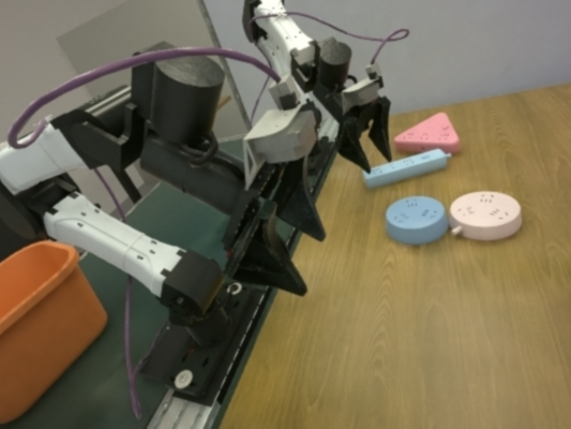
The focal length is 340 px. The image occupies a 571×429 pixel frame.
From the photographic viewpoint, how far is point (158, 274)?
45.2cm

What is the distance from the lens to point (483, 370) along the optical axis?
413 mm

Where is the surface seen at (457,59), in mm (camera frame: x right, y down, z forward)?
(486, -439, 997)

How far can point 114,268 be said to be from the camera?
847 millimetres

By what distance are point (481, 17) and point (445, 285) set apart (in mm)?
787

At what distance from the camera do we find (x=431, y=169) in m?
0.765

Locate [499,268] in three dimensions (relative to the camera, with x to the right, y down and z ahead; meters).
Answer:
(0.312, 0.079, 0.518)

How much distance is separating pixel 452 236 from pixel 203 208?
639 millimetres

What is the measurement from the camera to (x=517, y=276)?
500 millimetres

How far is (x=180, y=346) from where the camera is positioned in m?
0.552

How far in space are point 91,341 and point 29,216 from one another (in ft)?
1.026

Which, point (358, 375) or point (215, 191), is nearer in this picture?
point (215, 191)

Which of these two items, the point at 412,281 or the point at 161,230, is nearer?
the point at 412,281

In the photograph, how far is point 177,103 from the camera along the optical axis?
0.876 ft

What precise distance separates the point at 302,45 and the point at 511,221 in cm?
51.5

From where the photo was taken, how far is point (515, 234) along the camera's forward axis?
56.1 cm

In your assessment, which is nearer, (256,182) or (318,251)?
(256,182)
